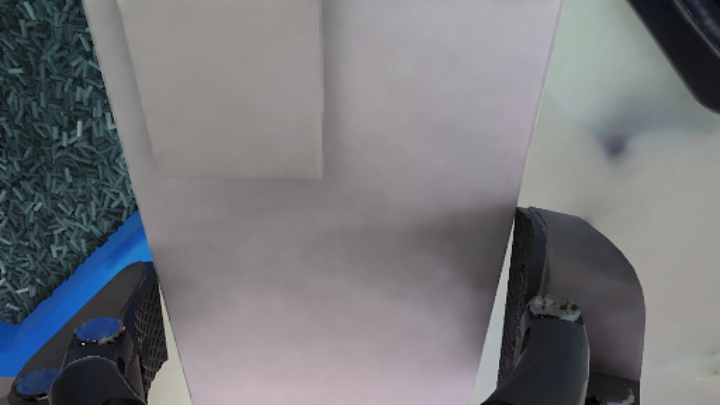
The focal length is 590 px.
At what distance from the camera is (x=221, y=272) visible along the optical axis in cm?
13.6

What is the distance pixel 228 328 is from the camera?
148 mm

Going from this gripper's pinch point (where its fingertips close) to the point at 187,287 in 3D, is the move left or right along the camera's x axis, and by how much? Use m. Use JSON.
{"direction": "left", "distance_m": 0.035}

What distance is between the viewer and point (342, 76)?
0.105 meters

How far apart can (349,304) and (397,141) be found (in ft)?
0.156

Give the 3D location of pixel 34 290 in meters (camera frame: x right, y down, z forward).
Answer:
(-0.208, 0.056, 0.376)

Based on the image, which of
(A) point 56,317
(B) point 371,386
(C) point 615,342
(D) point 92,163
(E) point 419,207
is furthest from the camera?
(A) point 56,317

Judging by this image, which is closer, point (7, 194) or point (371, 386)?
point (371, 386)

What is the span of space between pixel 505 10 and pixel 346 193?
0.047m

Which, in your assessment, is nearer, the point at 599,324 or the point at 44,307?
the point at 599,324

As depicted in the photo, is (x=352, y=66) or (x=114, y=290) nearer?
(x=352, y=66)

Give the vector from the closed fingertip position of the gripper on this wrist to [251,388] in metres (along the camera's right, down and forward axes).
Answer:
(-0.024, 0.033, 0.008)

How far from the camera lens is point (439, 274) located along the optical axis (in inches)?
5.35

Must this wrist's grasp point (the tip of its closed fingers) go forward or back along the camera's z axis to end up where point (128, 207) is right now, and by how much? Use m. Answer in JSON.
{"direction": "forward", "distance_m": 0.179}

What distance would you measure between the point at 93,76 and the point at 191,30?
234 millimetres

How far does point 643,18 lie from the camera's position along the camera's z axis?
0.735 feet

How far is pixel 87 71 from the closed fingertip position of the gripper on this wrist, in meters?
0.212

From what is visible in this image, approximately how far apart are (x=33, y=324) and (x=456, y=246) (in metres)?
0.334

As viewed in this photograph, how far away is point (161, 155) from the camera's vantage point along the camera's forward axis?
11.1 cm

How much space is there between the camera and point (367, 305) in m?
0.143

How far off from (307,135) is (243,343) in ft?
0.226

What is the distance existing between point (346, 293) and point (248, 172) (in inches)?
1.68

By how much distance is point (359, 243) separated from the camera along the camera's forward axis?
0.427 feet

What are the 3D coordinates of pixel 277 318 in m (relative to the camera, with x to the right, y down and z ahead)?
(-0.020, 0.029, 0.146)

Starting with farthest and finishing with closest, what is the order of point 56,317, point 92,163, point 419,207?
point 56,317 → point 92,163 → point 419,207

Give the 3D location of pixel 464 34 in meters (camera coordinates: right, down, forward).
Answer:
(0.018, -0.029, 0.100)

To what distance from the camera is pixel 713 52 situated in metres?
0.219
